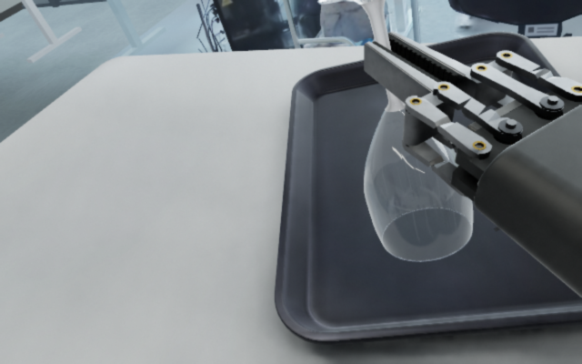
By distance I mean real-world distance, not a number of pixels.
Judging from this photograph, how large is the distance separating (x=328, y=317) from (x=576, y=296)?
0.182 metres

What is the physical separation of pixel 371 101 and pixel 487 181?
0.388 meters

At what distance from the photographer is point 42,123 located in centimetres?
80.4

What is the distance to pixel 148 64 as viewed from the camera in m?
0.880

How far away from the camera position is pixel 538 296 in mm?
322

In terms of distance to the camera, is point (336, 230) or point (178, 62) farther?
point (178, 62)

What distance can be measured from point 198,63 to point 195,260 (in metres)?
0.484

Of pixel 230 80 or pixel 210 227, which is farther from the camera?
pixel 230 80

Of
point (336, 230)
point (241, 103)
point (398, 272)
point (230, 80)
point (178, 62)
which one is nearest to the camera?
point (398, 272)

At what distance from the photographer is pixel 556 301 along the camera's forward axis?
315mm

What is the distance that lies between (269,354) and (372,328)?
89mm

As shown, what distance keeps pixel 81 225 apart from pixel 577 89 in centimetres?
52.7

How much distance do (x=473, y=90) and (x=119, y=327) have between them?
0.362m

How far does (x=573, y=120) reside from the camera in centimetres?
19.7

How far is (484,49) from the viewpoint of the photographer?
0.565m

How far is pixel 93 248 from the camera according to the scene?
1.646 feet

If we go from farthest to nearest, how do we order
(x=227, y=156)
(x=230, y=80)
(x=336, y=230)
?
(x=230, y=80) → (x=227, y=156) → (x=336, y=230)

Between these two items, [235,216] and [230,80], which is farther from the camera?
[230,80]

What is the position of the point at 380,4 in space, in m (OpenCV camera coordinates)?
(0.056, -0.110, 0.270)

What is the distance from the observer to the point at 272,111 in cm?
61.9

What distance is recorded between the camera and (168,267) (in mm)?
447

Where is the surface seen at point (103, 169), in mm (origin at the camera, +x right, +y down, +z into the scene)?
(-269, -18, 625)

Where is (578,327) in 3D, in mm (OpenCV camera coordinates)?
(199, 100, 302)
